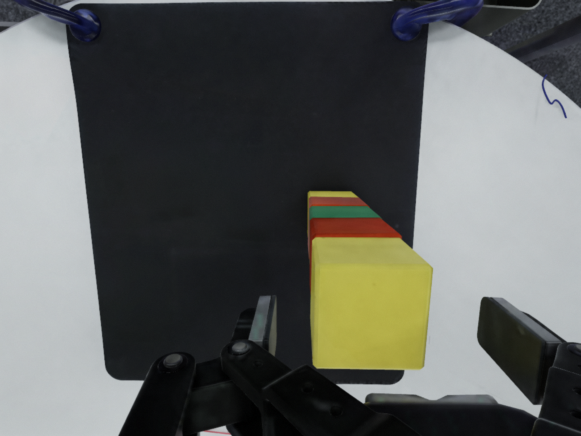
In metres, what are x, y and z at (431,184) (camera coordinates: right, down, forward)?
(0.156, -0.037, 0.391)

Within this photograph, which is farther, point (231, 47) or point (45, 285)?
point (45, 285)

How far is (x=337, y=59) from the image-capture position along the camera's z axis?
1.204ft

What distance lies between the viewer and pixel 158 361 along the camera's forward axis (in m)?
0.099

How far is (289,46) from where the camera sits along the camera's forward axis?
14.39 inches

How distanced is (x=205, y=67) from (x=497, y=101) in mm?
310

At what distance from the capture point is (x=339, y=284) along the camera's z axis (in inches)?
5.89

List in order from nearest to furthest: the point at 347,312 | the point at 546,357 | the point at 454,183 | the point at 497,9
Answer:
1. the point at 546,357
2. the point at 347,312
3. the point at 454,183
4. the point at 497,9

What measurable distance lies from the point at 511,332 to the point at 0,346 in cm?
55.7

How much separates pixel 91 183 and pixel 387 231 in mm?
345

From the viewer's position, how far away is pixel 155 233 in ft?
1.337

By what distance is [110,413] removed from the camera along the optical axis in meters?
0.458

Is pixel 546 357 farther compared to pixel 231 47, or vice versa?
pixel 231 47

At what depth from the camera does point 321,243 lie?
0.182 meters

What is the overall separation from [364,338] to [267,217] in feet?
0.850

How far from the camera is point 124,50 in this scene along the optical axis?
37.0 cm

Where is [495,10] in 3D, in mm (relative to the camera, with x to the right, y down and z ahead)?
(420, -425, 726)
